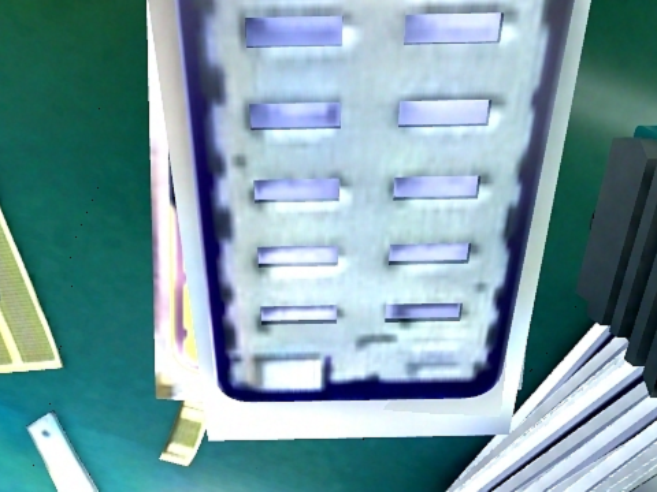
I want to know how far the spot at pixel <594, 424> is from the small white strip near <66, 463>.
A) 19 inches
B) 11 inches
B
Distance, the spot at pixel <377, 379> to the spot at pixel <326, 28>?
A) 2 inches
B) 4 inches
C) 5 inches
B
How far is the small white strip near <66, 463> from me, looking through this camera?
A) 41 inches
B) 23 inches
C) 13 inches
C
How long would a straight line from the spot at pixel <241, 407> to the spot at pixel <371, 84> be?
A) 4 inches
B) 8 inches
A
